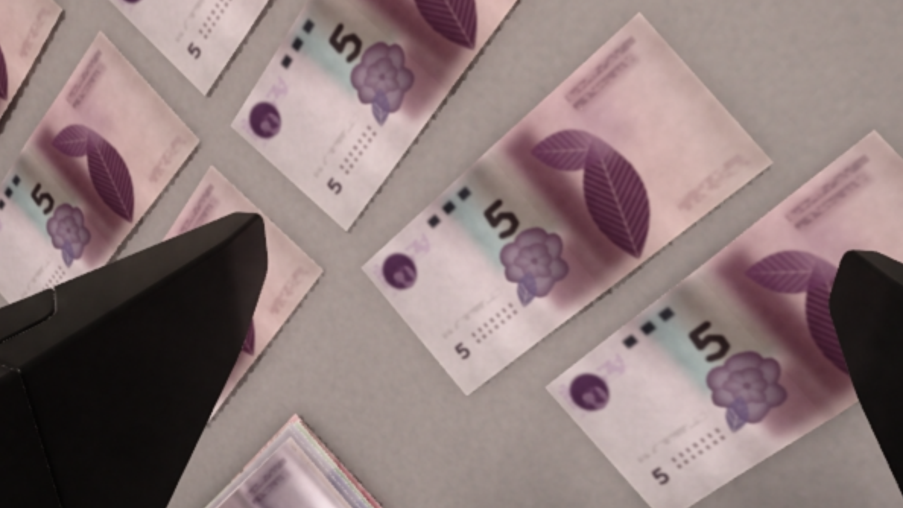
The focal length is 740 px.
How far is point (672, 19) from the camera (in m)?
0.23
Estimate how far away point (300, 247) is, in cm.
29.1
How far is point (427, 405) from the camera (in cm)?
28.5
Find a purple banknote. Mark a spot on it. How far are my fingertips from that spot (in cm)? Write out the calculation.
Where the fingertips would meet: at (544, 263), depth ≈ 11.3 cm
Purple banknote: at (672, 393), depth ≈ 25.2 cm
Forward = object depth − fingertip depth = 25.2 − 11.3 = 13.9 cm
Right of the fingertips ≈ 6.0 cm
Down from the fingertips ≈ 5.4 cm
Straight-line distance = √(forward² + right² + down²) = √(13.9² + 6.0² + 5.4²) = 16.1 cm
